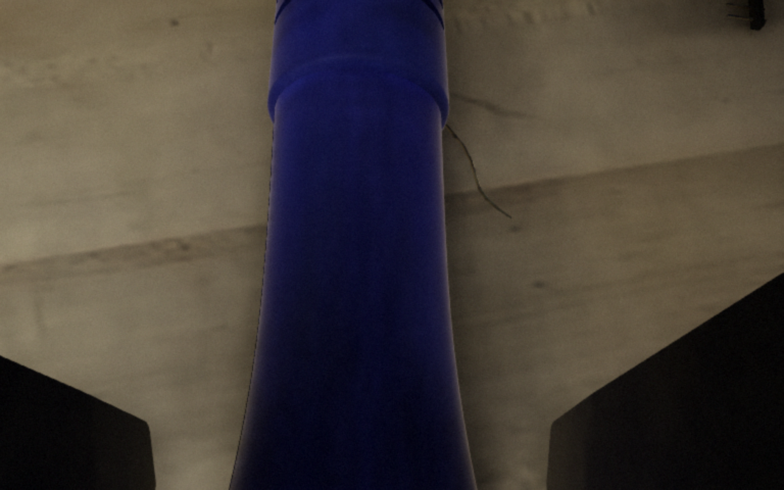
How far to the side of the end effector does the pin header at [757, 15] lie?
10.2cm right
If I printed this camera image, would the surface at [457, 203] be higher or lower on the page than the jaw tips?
higher
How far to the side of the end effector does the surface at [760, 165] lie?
9.4cm right
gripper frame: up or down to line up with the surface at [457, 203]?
up
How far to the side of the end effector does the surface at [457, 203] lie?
2.1cm right
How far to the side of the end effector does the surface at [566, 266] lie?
4.4cm right
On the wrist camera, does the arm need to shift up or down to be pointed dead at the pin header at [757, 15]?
up
